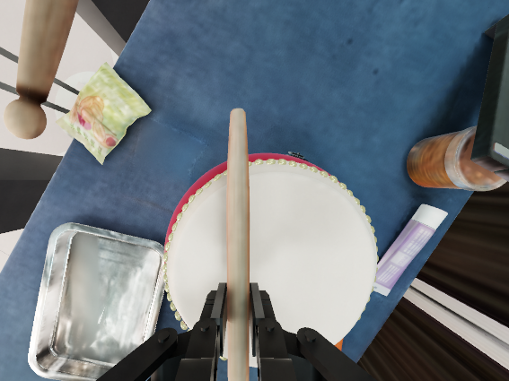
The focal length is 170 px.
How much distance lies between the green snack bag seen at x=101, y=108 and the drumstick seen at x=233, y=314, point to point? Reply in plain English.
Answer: A string stretched from the green snack bag seen at x=101, y=108 to the drumstick seen at x=233, y=314 would measure 29.2 cm.
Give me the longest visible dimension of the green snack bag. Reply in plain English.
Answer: The overall length of the green snack bag works out to 10.9 cm.
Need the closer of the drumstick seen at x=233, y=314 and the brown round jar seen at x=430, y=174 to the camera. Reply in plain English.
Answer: In the comparison between the drumstick seen at x=233, y=314 and the brown round jar seen at x=430, y=174, the closer to the camera is the drumstick.
